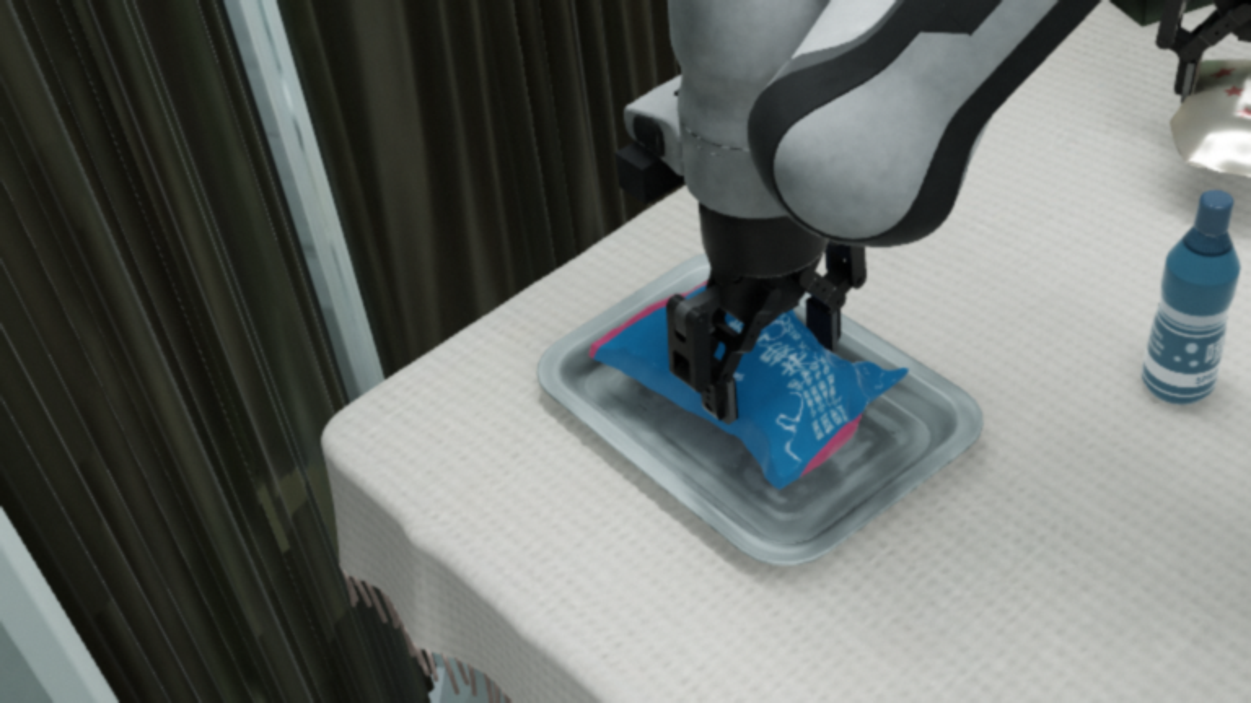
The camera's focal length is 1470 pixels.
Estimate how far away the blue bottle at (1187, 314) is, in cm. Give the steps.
Physical size ≈ 4.2 cm
Opposite edges: (1156, 308), (1226, 323)
Apparent size = √((1226 - 1156)² + (323 - 308)²) = 72 px
Depth = focal length · physical size / apparent size = 1470 · 4.2 / 72 = 85.8 cm
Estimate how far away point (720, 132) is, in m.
0.763
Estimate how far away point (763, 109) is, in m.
0.655
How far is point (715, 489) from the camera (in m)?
0.939
